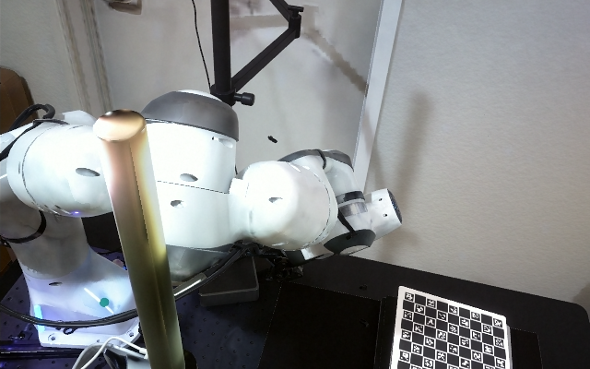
### Can you see whether point (x=579, y=18) or point (x=211, y=367) is farther from the camera? Tell me briefly.
Measured from the camera, the farther of point (x=579, y=18) and point (x=211, y=367) is point (x=579, y=18).

### distance from camera to point (x=278, y=163) (cm)? Tell me briefly.
The z-distance from the camera to point (x=278, y=163) is 62.7 cm.

### From where this photo was taken, how far away is point (x=424, y=78) (cm)? Tell me briefly.
Seen from the camera, point (x=424, y=78) lies at a depth of 145.5 cm.

### Give me the direct distance from point (x=278, y=163) to point (x=424, y=78). Give it in cm. Tell me briefly.
As the crow flies, point (x=278, y=163) to point (x=424, y=78) is 94.0 cm.

### What's the z-distance of point (x=23, y=217) from the camera (cm)? Tell me briefly.
The estimated depth of point (x=23, y=217) from the camera is 77.7 cm.

